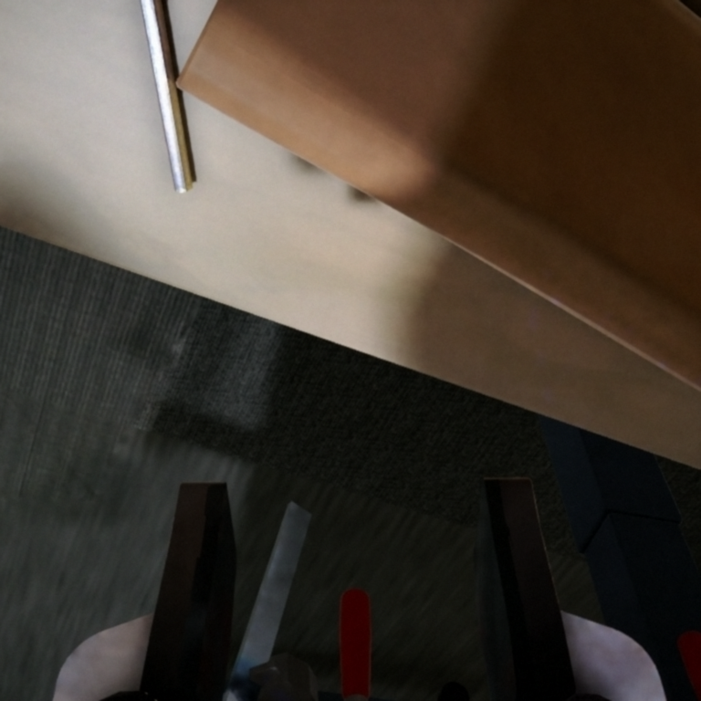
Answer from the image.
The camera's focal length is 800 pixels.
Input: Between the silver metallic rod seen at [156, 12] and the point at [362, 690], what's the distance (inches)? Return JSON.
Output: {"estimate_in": 17.9}
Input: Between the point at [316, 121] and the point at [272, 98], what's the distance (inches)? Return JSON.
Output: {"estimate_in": 0.3}
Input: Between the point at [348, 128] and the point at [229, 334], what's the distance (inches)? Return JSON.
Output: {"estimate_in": 41.7}
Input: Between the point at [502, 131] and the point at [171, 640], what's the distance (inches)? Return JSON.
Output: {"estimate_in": 3.7}
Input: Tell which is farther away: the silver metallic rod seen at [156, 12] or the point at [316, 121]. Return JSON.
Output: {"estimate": "silver metallic rod seen at [156, 12]"}
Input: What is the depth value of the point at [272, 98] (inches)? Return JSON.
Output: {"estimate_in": 4.7}
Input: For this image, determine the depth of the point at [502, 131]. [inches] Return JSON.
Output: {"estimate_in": 5.2}
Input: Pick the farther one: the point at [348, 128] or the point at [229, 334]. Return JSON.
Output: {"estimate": "point at [229, 334]"}
